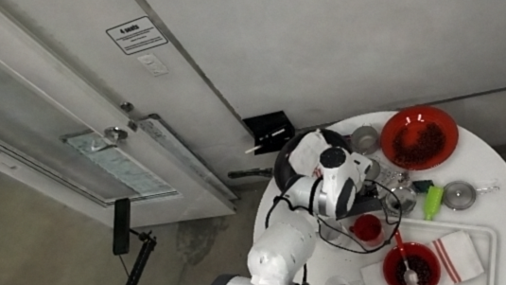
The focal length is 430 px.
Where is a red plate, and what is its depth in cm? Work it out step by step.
Pixel: (412, 117)
Edge pixels: (380, 138), (458, 138)
Apparent span = 458 - 380 = 78 px
True span ≈ 26.0 cm
Distance = focal length · true span / apparent span = 430 · 26.0 / 78 = 143.3 cm
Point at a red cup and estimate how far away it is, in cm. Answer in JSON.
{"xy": [374, 231], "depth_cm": 144.8}
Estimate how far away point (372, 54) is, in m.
1.55
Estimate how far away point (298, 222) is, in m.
0.92
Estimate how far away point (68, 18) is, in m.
1.49
